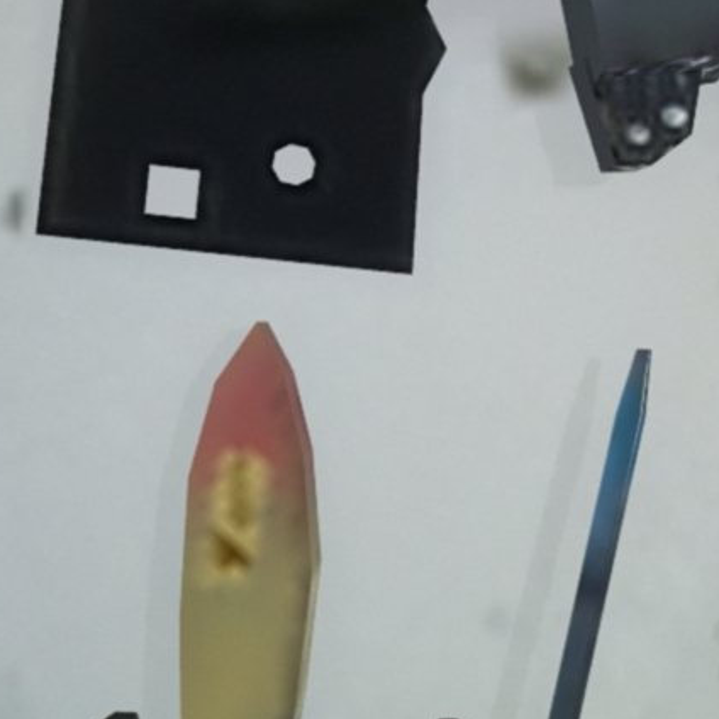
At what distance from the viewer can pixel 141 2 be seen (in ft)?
0.416

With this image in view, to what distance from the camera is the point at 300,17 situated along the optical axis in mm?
128

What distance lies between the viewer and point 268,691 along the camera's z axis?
11.5 cm

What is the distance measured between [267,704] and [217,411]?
0.042 metres

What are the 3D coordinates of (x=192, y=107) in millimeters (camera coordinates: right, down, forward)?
(-25, -38, 126)

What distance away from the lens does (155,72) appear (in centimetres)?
12.6

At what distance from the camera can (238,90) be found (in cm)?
12.7

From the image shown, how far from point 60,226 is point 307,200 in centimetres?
3.7

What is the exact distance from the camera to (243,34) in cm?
12.7

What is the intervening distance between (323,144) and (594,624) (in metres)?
0.082

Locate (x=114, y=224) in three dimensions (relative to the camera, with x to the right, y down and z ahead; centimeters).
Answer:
(-3.6, -2.0, 12.5)

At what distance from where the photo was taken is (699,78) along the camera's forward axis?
0.121 m

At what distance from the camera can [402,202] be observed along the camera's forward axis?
0.127 meters

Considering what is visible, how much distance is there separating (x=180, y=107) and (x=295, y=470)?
0.057 metres
